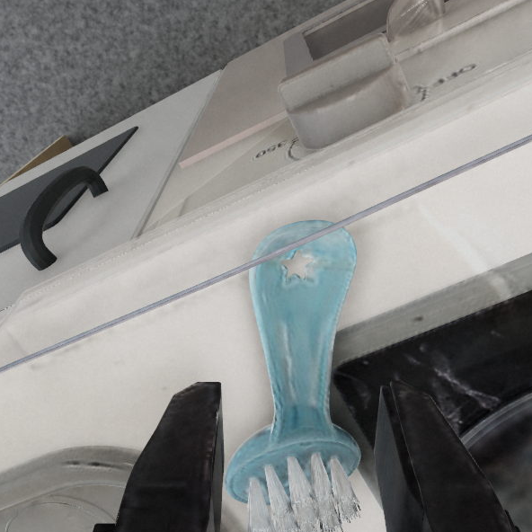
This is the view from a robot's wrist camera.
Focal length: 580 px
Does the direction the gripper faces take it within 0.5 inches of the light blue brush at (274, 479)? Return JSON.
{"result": false}
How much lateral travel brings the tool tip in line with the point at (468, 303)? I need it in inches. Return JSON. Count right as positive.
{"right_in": 1.9}
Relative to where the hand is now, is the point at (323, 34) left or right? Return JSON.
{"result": "right"}
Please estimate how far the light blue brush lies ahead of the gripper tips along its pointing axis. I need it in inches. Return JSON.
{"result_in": 0.3}
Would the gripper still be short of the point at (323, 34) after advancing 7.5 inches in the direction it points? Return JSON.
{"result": true}
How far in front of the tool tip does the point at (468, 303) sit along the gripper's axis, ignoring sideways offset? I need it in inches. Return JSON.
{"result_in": 1.1}
